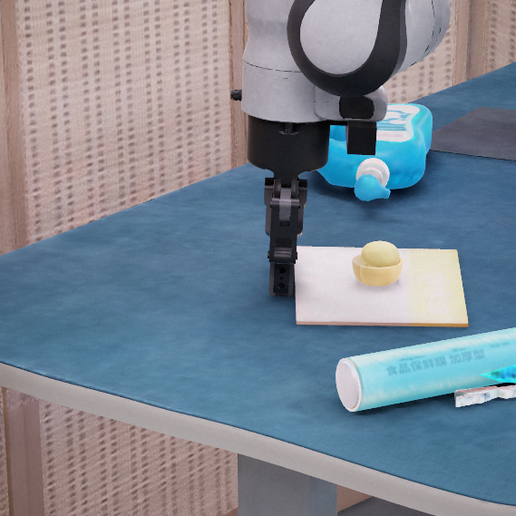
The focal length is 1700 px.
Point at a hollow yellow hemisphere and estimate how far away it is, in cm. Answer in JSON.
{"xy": [377, 279], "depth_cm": 156.3}
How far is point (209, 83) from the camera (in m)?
2.342
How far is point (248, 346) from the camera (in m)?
1.440
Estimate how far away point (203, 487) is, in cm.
251.2
